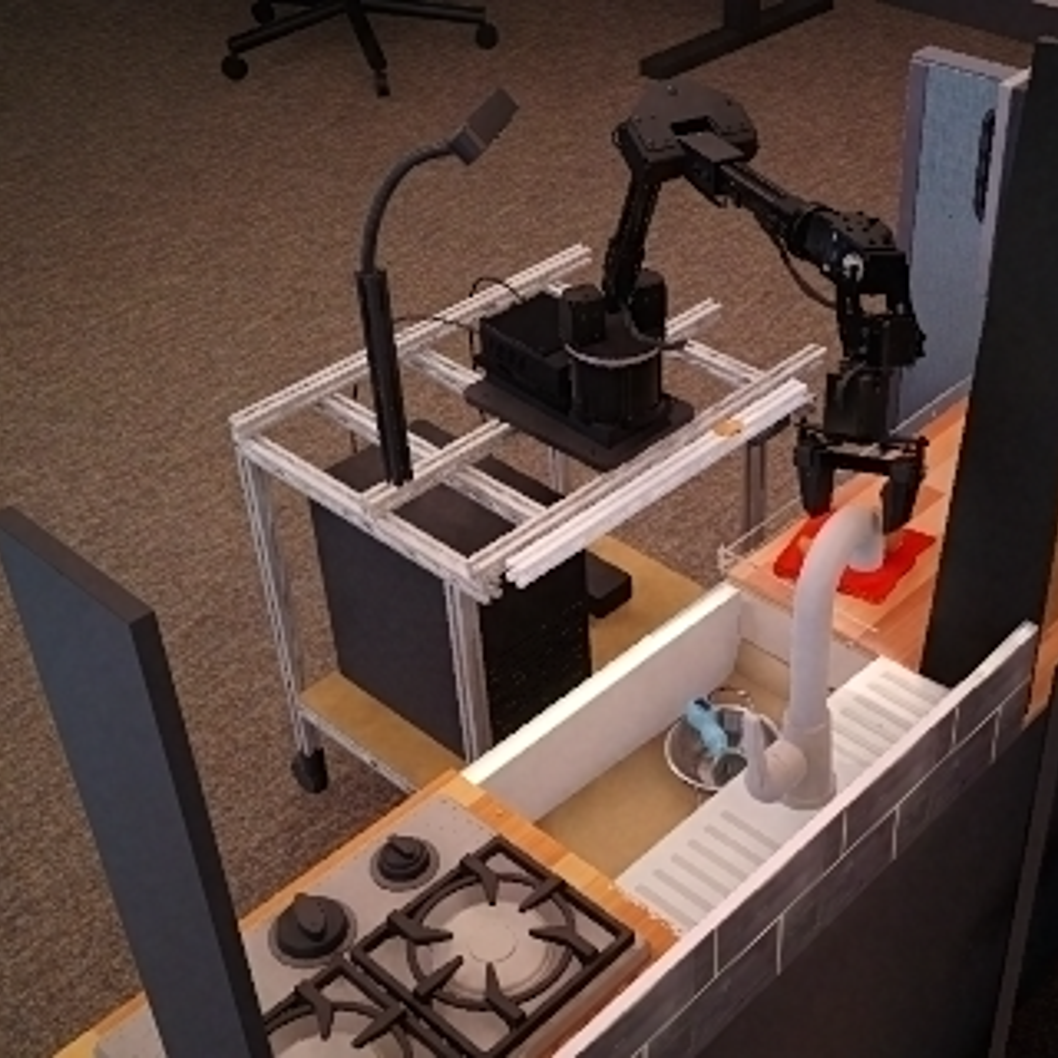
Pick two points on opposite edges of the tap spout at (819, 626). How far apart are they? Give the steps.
Physical span ≈ 15.4 cm
Endpoints: (790, 707), (863, 506)
Span in pixels = √((863 − 790)² + (707 − 506)²) = 214 px
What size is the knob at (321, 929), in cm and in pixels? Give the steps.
Physical span ≈ 4.7 cm
Endpoints: (278, 922), (346, 933)
Span in pixels = √((346 − 278)² + (933 − 922)²) = 69 px
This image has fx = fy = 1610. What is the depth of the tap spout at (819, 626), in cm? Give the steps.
Depth = focal length × physical span ÷ span in pixels = 1610 × 15.4 ÷ 214 = 115.9 cm
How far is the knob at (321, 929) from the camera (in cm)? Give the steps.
Depth = focal length × physical span ÷ span in pixels = 1610 × 4.7 ÷ 69 = 109.7 cm
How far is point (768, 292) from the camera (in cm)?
288.8
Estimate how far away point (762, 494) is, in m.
1.781
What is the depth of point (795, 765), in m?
1.136
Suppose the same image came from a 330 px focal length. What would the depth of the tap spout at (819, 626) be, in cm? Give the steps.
Depth = focal length × physical span ÷ span in pixels = 330 × 15.4 ÷ 214 = 23.7 cm
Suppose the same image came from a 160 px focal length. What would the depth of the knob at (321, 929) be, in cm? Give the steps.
Depth = focal length × physical span ÷ span in pixels = 160 × 4.7 ÷ 69 = 10.9 cm
